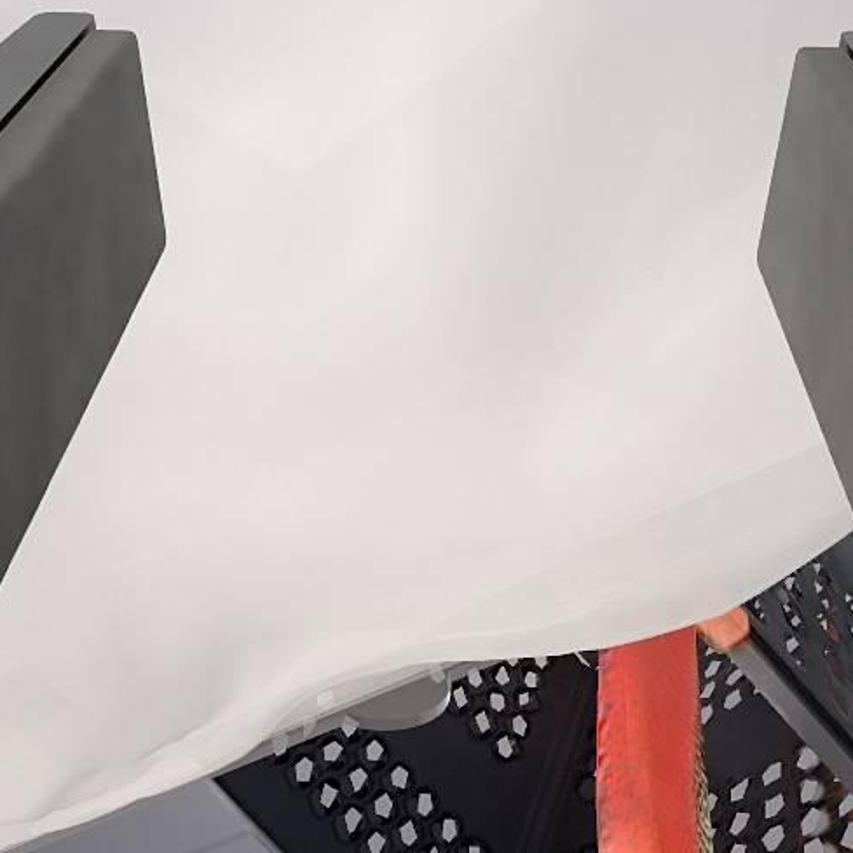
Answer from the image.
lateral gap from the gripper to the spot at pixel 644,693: 5.7 centimeters right
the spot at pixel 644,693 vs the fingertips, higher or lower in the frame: lower
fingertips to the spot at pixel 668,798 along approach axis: 11.8 centimeters
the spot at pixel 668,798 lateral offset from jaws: 5.9 centimeters right
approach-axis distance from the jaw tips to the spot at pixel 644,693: 16.0 centimeters
